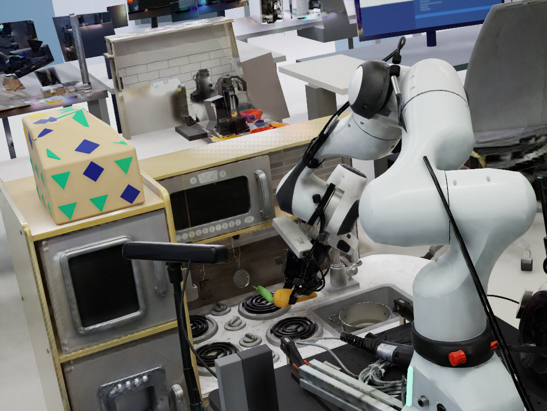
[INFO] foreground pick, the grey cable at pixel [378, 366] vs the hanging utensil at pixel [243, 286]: the grey cable
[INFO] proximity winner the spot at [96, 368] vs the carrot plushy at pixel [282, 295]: the spot at [96, 368]
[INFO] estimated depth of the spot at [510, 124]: 12.1 ft
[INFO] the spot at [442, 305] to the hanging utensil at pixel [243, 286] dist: 3.2 ft
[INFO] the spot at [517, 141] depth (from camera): 11.8 ft
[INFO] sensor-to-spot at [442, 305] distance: 4.2 ft
